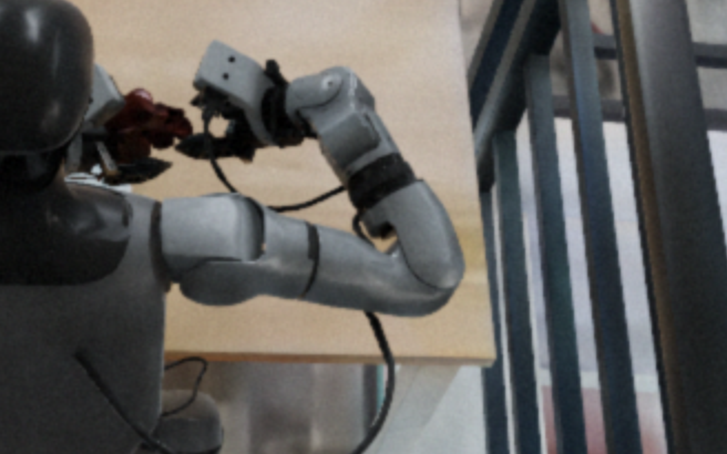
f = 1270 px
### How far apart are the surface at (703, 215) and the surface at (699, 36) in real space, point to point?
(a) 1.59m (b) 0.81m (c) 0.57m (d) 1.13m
(a) 1.59m

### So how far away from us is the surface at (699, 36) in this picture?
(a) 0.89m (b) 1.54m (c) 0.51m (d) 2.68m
(d) 2.68m

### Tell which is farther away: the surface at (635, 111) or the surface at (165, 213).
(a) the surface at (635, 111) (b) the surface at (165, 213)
(a) the surface at (635, 111)

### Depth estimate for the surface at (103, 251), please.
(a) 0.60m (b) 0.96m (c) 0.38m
(b) 0.96m

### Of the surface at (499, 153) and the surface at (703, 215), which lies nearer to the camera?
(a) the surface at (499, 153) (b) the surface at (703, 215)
(b) the surface at (703, 215)

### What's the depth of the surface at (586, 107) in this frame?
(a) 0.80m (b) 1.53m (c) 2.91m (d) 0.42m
(b) 1.53m

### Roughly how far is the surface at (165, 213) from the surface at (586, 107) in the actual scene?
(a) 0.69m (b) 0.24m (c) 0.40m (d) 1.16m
(a) 0.69m

